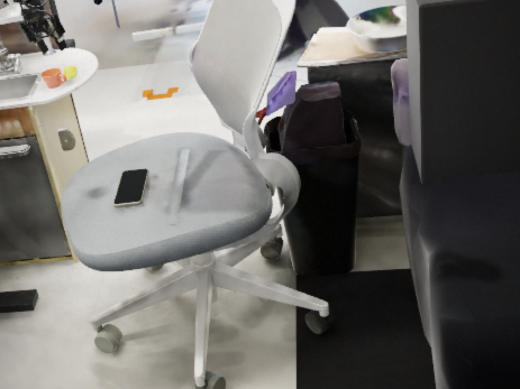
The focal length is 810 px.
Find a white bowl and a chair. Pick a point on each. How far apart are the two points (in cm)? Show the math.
White bowl: pixel (375, 34), depth ≈ 225.4 cm
Chair: pixel (235, 203), depth ≈ 184.1 cm
Offset in the image plane ≈ 63.0 cm
Depth offset = 225.4 - 184.1 = 41.3 cm
Distance = sqrt(offset in the image plane^2 + depth offset^2) = sqrt(63.0^2 + 41.3^2) = 75.3 cm
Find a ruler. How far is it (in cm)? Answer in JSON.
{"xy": [176, 197], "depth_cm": 189.5}
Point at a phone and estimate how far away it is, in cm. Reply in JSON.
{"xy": [135, 191], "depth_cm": 193.8}
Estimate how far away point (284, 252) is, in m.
2.402
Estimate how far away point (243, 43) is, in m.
1.880
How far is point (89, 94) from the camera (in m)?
3.643
